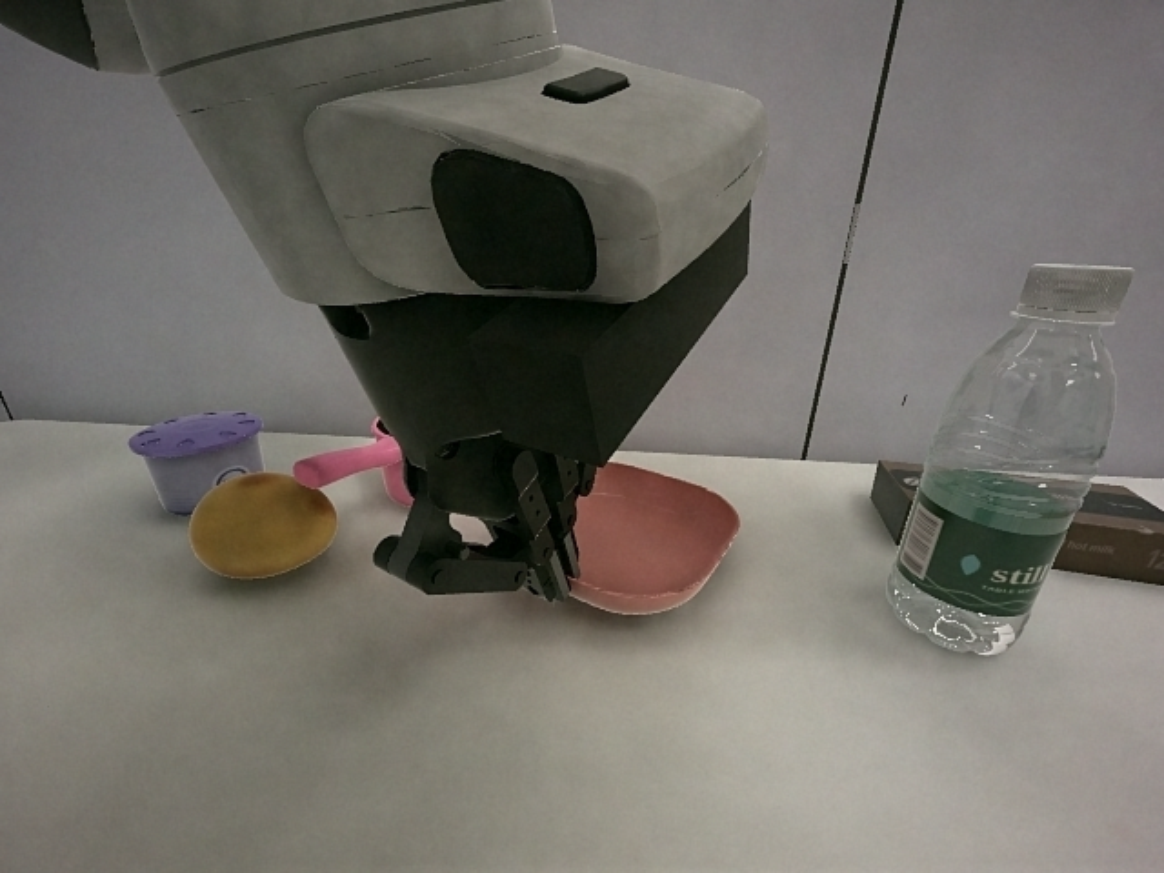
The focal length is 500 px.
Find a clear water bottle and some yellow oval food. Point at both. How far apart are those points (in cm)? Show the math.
Clear water bottle: at (968, 586), depth ~ 22.6 cm
Yellow oval food: at (282, 521), depth ~ 26.7 cm
Difference across the image ~ 33.9 cm
Depth difference = 26.7 - 22.6 = 4.1 cm
Straight-line distance = sqrt(difference across the image**2 + depth difference**2) = sqrt(33.9**2 + 4.1**2) = 34.1 cm
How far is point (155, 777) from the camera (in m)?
0.182
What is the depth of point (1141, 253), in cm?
36.8
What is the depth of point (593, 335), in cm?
8.4
